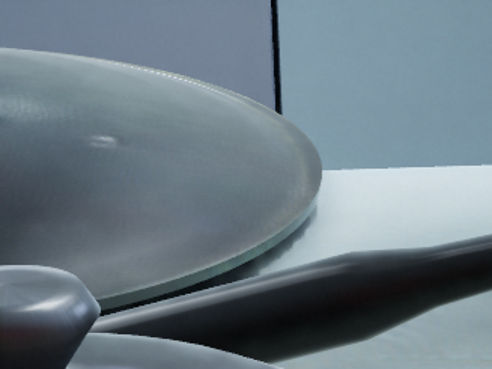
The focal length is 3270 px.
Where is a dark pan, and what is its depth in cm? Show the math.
Position in the image: (369, 289)
Endpoints: (333, 256), (355, 343)
Span in pixels = sqrt((355 - 333)^2 + (343 - 256)^2) = 90 px
Physical span ≈ 2.5 cm
Distance from the camera = focal length * physical span / span in pixels = 3270 * 2.5 / 90 = 90.8 cm
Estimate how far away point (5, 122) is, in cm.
113.4
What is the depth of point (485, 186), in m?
1.160
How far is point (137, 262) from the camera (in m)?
1.054
